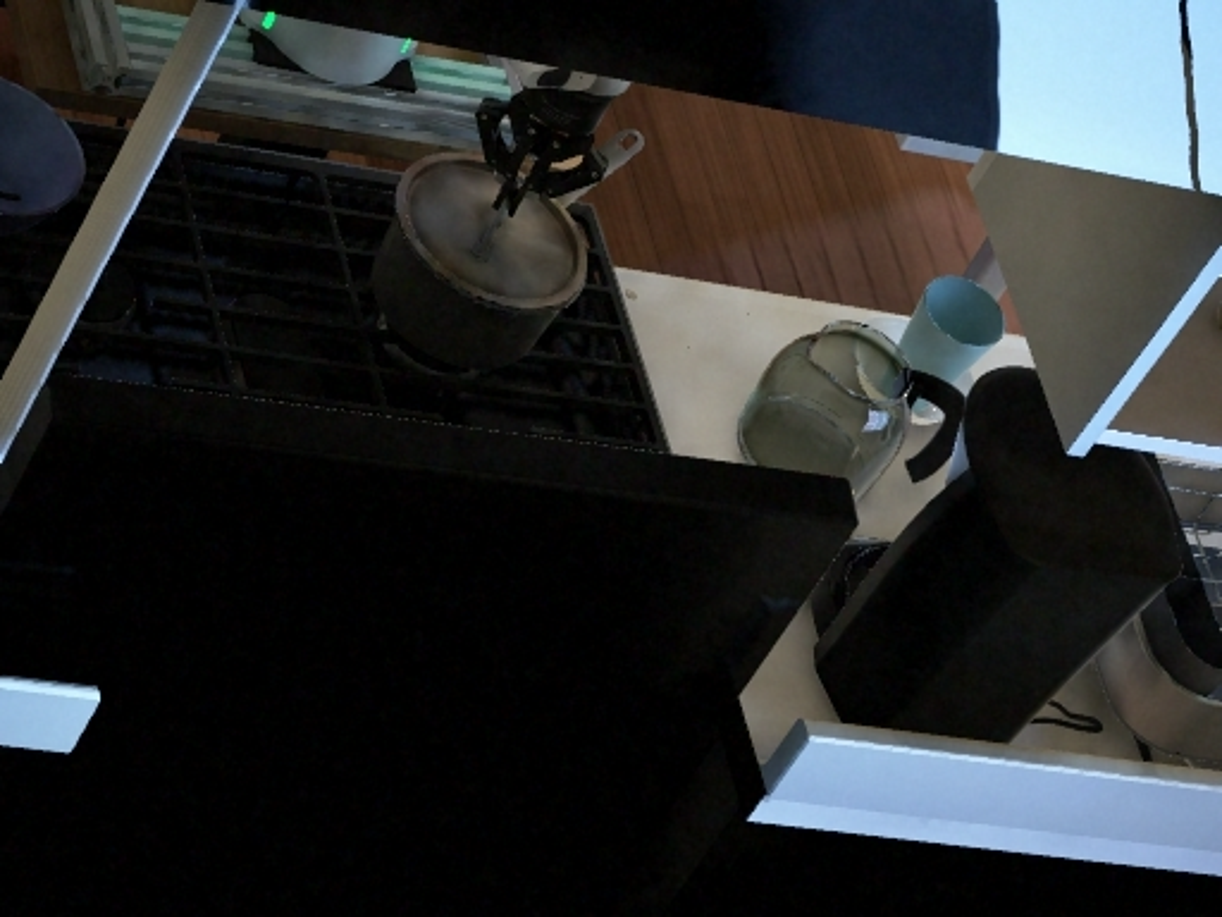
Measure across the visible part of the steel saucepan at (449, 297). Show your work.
Actual size ~ 16.8 cm
Opposite edges: (372, 274), (546, 327)
Size in the image = sqrt((546 - 372)**2 + (327 - 274)**2) = 182 px
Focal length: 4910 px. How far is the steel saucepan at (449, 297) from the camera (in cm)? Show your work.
Distance from the camera = focal length * actual size / size in the image = 4910 * 16.8 / 182 = 453.2 cm
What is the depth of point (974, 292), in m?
4.785
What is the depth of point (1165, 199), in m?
4.017
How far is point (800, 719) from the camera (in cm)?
433.6
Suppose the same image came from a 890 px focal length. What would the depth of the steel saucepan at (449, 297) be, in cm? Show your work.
Distance from the camera = focal length * actual size / size in the image = 890 * 16.8 / 182 = 82.2 cm
